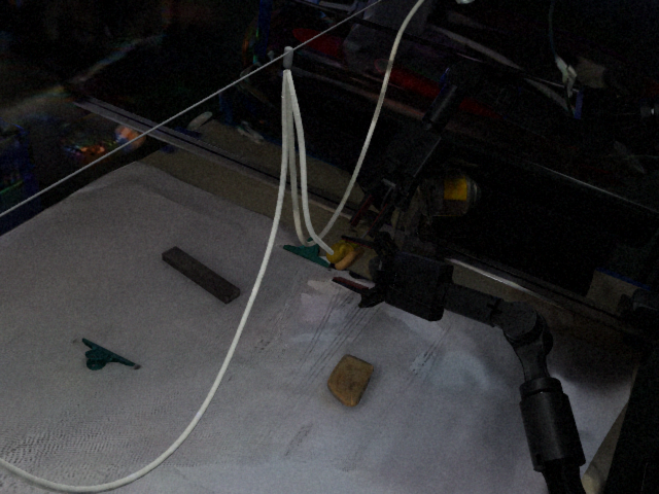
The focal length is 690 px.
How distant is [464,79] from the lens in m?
1.35

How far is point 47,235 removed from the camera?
70.35 inches

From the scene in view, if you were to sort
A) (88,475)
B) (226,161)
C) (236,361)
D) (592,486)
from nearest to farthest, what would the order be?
(88,475) → (592,486) → (236,361) → (226,161)

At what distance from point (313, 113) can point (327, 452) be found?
1413mm

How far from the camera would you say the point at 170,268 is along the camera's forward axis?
174.0 cm

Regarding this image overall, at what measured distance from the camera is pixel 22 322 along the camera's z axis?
1.53 m

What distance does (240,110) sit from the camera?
2.52 meters

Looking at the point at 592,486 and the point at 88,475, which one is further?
the point at 592,486

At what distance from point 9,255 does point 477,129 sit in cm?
145.5

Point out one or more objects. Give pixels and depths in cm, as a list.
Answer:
- aluminium rail [588, 309]: 179.7 cm
- tan block [345, 390]: 146.3 cm

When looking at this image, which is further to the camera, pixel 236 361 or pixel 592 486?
pixel 236 361

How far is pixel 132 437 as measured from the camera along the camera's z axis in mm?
1329

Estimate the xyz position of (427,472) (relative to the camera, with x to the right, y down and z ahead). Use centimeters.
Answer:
(19.1, 44.0, 134.4)

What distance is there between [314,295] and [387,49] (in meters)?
1.09

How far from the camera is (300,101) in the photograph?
8.188 ft

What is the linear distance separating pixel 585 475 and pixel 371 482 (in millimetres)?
441

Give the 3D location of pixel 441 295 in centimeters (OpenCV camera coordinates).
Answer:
(18.1, 7.9, 111.8)

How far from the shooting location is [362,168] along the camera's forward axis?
2.21 metres
